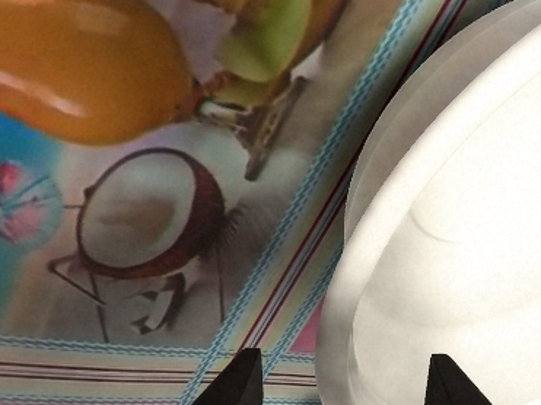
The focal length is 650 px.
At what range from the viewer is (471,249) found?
18.2 centimetres

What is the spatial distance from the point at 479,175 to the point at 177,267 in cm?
7.9

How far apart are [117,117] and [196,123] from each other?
0.015m

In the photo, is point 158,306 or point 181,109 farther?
point 158,306

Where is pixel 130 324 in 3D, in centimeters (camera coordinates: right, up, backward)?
(-3.3, -2.9, -15.8)

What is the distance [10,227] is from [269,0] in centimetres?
6.6

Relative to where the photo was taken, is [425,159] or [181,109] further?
[181,109]

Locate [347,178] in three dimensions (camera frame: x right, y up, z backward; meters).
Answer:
(0.018, 0.006, -0.153)

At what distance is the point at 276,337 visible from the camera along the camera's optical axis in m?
0.179

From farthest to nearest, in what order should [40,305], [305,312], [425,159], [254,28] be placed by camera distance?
[305,312] → [40,305] → [254,28] → [425,159]

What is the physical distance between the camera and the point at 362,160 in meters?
0.133

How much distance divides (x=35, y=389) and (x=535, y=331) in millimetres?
136

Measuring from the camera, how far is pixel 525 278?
18.8 cm

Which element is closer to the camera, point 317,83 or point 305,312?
point 317,83

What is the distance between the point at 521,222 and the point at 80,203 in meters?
0.120

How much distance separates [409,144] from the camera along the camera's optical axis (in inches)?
4.31

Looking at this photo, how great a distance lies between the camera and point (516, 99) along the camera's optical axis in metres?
0.151

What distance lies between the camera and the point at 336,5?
0.413 feet

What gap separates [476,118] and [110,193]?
0.076m

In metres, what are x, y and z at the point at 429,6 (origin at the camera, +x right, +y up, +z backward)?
(0.032, 0.040, -0.132)

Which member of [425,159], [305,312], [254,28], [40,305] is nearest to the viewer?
[425,159]

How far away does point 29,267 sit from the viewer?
0.140 m

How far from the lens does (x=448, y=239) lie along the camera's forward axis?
0.571 ft
